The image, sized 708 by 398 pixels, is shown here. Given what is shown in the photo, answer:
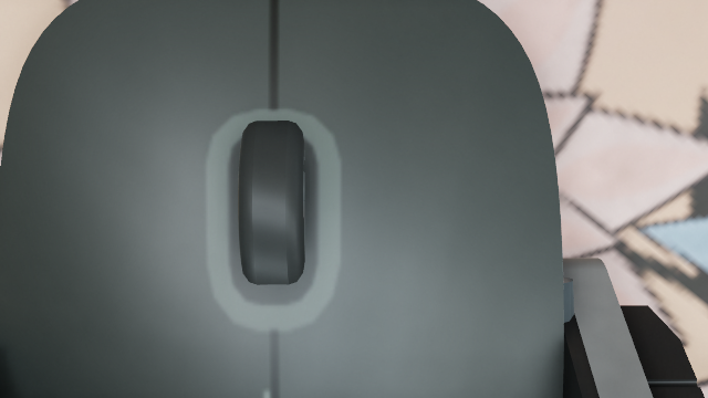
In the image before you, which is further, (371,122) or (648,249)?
(648,249)

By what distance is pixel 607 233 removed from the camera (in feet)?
0.390

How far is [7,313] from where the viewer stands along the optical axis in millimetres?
80

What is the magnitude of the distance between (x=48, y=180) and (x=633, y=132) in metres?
0.078

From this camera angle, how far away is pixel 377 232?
0.075 meters

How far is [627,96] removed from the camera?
0.110m

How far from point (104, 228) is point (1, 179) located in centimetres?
1.3

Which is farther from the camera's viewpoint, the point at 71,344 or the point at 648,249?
the point at 648,249

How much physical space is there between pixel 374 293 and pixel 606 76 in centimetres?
5.4

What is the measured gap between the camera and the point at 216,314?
0.244 ft

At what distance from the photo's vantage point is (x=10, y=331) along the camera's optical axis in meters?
0.080

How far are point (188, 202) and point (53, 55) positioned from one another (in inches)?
0.80

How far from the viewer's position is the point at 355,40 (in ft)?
0.249

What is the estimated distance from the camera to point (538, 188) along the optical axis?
79 mm

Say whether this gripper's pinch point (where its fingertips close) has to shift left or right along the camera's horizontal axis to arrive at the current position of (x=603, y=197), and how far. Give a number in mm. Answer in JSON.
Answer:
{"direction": "right", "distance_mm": 44}

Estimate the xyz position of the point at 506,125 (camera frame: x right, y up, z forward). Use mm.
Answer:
(15, 7, 78)

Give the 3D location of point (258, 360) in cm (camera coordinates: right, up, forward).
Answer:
(-0.9, -1.5, 7.4)

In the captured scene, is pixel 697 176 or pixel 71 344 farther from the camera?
pixel 697 176

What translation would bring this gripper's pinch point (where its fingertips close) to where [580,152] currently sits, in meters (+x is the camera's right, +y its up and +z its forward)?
(0.040, 0.022, 0.018)

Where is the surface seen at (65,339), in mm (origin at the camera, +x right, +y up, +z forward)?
(-28, -14, 77)

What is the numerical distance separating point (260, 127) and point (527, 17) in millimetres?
48

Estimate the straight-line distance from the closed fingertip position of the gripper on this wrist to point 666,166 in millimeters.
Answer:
59

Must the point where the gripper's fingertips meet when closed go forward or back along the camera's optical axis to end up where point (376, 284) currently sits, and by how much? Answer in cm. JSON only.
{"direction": "back", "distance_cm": 2.1}

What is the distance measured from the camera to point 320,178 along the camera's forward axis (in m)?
0.074
